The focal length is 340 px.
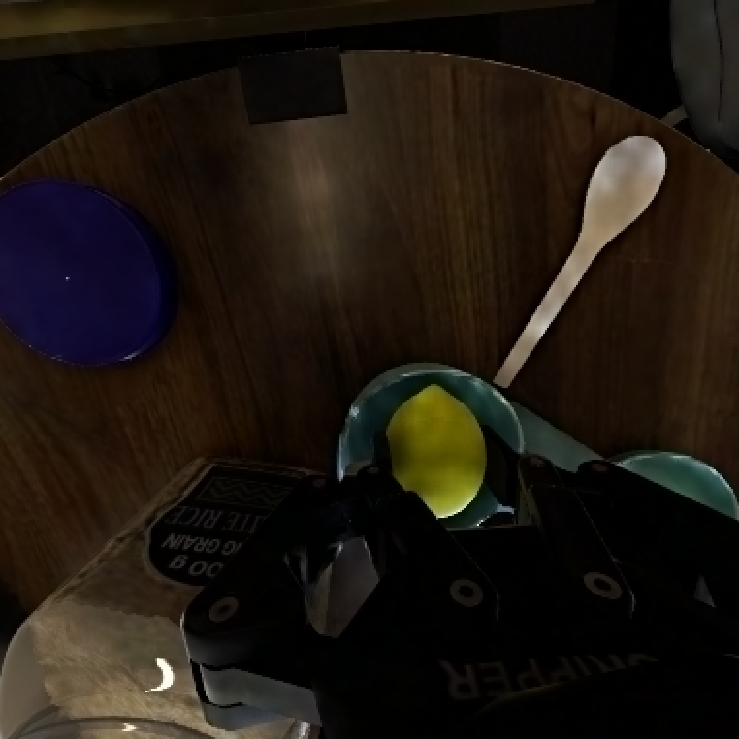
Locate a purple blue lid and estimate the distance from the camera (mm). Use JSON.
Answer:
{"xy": [101, 258], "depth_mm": 178}

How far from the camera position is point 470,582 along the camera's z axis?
63mm

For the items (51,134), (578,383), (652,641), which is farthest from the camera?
(51,134)

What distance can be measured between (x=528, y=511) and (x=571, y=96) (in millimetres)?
211

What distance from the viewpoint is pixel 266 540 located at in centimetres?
8.4

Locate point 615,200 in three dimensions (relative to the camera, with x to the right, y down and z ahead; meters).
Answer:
(0.137, -0.092, 0.192)

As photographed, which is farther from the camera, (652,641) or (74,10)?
(74,10)

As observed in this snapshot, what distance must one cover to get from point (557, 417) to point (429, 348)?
0.325 ft

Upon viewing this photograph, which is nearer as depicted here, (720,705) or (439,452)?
(720,705)

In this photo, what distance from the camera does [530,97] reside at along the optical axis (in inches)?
7.19

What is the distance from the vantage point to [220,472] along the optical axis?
0.635ft

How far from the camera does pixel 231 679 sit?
6.2cm

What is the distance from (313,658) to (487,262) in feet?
0.644

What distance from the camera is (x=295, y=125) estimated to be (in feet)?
0.599

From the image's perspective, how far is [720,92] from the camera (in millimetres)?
760

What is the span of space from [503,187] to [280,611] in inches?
8.44

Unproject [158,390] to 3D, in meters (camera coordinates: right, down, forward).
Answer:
(-0.130, 0.015, 0.209)

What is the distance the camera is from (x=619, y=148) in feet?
0.594
